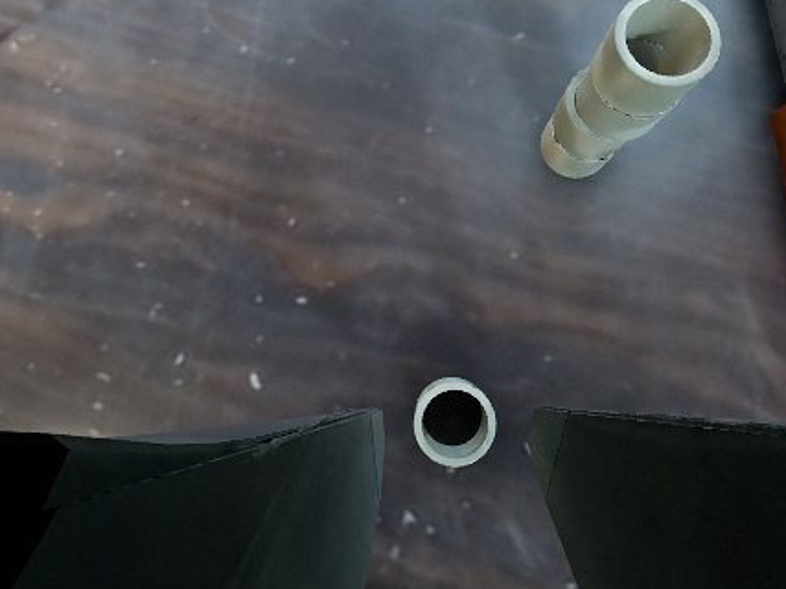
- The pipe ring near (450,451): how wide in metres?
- About 0.021 m, judging by the image.
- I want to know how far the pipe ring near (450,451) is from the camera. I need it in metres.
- About 0.094 m.
